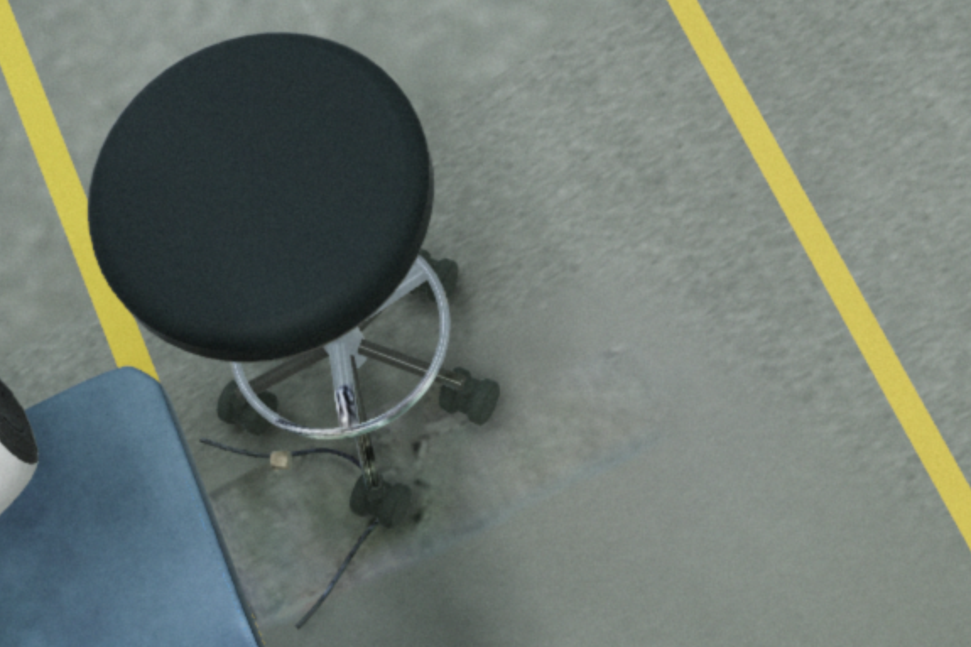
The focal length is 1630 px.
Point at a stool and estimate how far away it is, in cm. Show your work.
Location: (284, 176)
Endpoints: (209, 358), (433, 169)
Span in pixels = sqrt((433 - 209)**2 + (358 - 169)**2) = 293 px
Real span ~ 25.9 cm
Depth = focal length * real span / span in pixels = 1630 * 25.9 / 293 = 144.1 cm
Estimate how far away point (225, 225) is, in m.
1.449
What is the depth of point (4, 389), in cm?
94.0
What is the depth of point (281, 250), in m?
1.431
